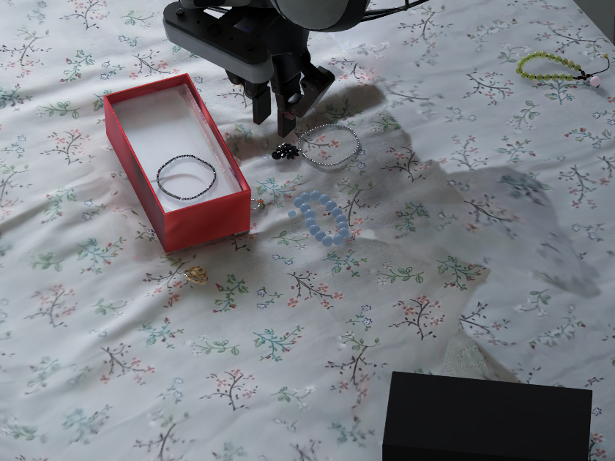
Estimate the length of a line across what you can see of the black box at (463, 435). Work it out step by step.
Physical size ~ 18.5 cm
Edges: (384, 428), (588, 448)
Apparent size = sqrt((588 - 384)**2 + (448 - 428)**2) = 205 px
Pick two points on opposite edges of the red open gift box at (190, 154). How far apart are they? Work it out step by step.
Physical size ~ 10.6 cm
Edges: (131, 184), (223, 138)
Apparent size = sqrt((223 - 131)**2 + (184 - 138)**2) = 103 px
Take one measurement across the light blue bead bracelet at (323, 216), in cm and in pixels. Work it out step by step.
Physical size ~ 3.8 cm
Edges: (307, 228), (338, 207)
Apparent size = sqrt((338 - 307)**2 + (228 - 207)**2) = 37 px
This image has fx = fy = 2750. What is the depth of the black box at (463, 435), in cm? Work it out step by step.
Depth = focal length * physical size / apparent size = 2750 * 18.5 / 205 = 248.2 cm
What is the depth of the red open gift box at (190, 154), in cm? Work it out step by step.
Depth = focal length * physical size / apparent size = 2750 * 10.6 / 103 = 283.0 cm
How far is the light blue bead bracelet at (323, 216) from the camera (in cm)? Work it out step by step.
Depth = focal length * physical size / apparent size = 2750 * 3.8 / 37 = 282.4 cm
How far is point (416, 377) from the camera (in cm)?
254.9
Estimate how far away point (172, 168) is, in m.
2.789
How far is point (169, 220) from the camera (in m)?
2.724
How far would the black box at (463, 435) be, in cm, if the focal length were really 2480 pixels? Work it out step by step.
Depth = focal length * physical size / apparent size = 2480 * 18.5 / 205 = 223.8 cm
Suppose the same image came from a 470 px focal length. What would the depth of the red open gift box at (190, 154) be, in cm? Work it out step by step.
Depth = focal length * physical size / apparent size = 470 * 10.6 / 103 = 48.4 cm
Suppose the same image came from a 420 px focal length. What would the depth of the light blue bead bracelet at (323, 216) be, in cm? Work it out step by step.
Depth = focal length * physical size / apparent size = 420 * 3.8 / 37 = 43.1 cm
